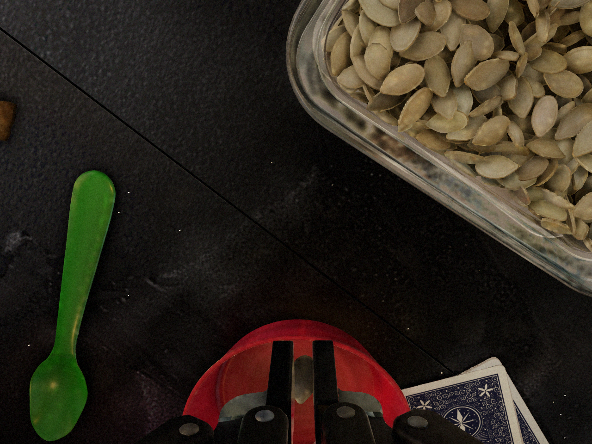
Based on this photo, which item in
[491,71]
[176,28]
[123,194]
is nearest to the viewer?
[491,71]

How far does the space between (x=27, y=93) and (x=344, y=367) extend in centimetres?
22.5

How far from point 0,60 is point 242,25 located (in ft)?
0.404

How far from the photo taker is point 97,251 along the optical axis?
0.287 metres

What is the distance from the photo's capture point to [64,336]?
295 millimetres

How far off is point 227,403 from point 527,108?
167 mm

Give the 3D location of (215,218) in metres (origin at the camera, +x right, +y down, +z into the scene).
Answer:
(-0.043, -0.002, 0.287)

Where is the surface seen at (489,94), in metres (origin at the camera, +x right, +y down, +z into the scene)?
(0.080, -0.053, 0.220)

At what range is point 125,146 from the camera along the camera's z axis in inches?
10.94

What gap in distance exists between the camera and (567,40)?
0.220 metres

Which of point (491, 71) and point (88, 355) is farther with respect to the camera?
point (88, 355)

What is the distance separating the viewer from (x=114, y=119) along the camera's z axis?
27.4cm

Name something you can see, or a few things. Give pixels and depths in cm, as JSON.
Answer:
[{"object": "green spoon", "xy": [83, 251], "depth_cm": 28.6}]

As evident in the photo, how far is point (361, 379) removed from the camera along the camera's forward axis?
30.9cm

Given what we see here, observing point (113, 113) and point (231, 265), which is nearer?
point (113, 113)

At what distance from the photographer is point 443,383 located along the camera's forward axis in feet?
1.011

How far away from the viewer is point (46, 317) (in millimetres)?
306

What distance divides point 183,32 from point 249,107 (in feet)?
0.158
